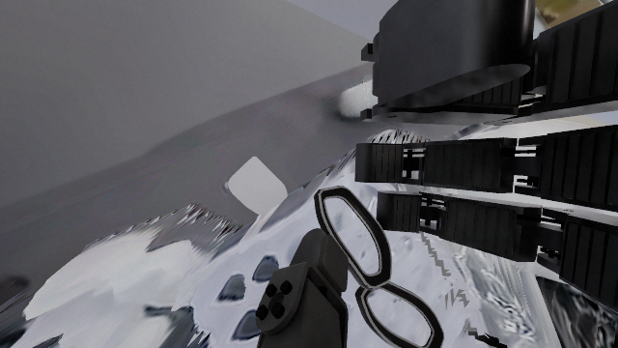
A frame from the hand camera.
- larger camera distance point [551, 315] or point [480, 255]: Point [551, 315].
- depth at point [162, 251]: 11.3 centimeters.
- line length point [556, 125] to point [162, 251]: 42.0 centimeters.
- distance from camera to the flat light grey sheet at pixel [266, 189]: 15.4 centimeters.
- point [462, 154] camera range: 9.1 centimeters.
